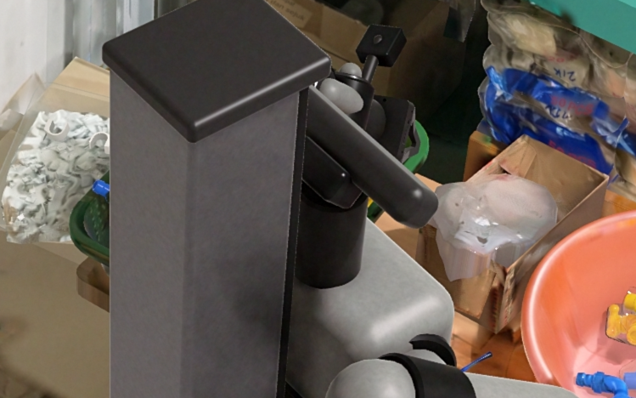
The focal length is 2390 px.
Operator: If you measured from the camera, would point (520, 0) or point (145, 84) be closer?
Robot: Point (145, 84)
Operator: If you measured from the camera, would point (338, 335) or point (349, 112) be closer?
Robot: Point (338, 335)
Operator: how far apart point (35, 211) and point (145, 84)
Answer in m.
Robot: Approximately 1.24 m
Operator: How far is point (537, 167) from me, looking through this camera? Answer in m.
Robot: Approximately 2.77 m
